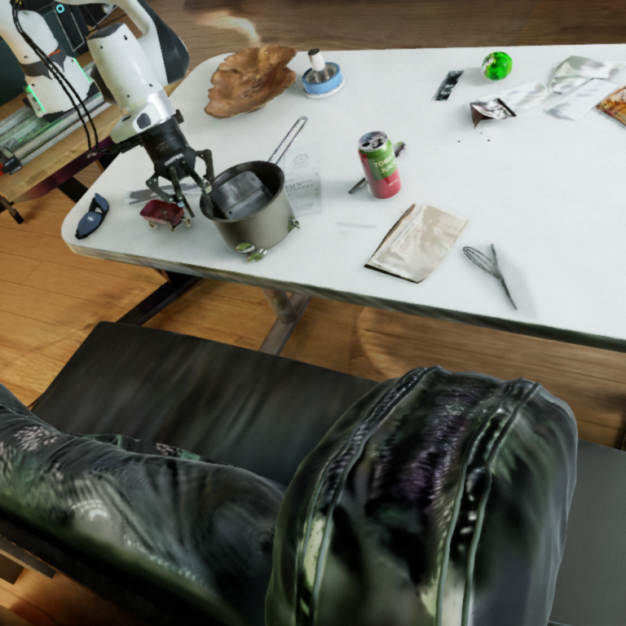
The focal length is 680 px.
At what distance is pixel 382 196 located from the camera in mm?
1328

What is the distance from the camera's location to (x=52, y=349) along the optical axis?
7.951 feet

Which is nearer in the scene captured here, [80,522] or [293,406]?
[80,522]

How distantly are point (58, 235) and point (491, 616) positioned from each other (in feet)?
8.58

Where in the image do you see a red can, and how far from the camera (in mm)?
[372,149], 1251 mm

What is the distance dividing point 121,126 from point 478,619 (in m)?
0.94

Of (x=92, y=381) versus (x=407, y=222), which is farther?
(x=92, y=381)

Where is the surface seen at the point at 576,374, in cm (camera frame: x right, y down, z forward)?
(69.6, 16.2, 180.4)

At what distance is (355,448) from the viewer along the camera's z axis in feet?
2.77

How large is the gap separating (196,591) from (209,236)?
704mm

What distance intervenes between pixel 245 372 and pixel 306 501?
674 millimetres

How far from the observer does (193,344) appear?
1.54 m

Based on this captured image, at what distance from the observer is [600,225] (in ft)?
3.75

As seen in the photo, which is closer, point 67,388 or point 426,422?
point 426,422

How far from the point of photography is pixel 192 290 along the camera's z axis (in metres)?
2.42

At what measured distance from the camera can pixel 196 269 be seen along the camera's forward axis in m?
1.39

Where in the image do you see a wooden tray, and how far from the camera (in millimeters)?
(249, 77), 1766 millimeters

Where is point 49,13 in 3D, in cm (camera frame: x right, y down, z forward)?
(-78.6, -89.3, 203.8)

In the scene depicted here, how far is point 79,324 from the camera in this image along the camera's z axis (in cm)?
247.3

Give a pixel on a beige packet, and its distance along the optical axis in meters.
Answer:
[416,233], 1.239 meters

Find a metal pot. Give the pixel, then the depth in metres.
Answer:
[269,231], 1.306 metres
